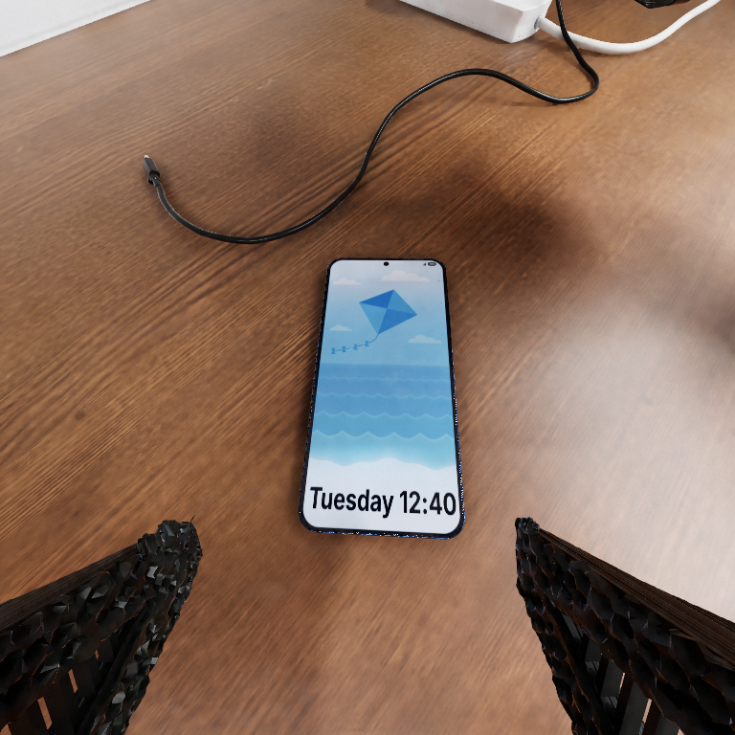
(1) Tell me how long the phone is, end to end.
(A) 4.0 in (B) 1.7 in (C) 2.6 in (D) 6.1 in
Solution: (D) 6.1 in
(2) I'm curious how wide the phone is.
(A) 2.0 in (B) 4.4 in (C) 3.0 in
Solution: (C) 3.0 in
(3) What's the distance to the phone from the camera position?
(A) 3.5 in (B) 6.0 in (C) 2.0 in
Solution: (B) 6.0 in
